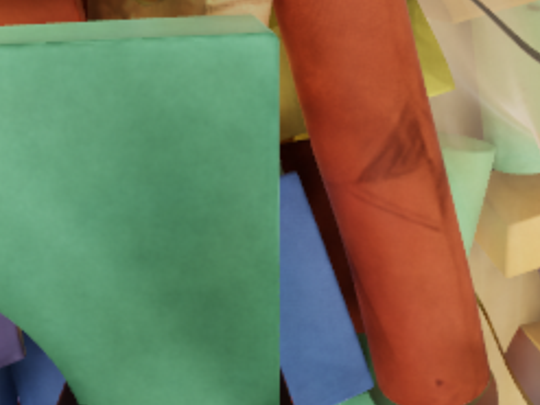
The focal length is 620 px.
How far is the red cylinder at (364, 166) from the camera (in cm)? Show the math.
Physical size ≈ 3.5 cm
Endpoints: (321, 177), (441, 149)
Size in the image = sqrt((441 - 321)^2 + (177 - 149)^2) = 123 px
Distance from the camera = focal length * physical size / size in the image = 620 * 3.5 / 123 = 17.6 cm
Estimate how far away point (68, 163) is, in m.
0.10
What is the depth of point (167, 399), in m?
0.11
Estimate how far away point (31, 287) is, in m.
0.11
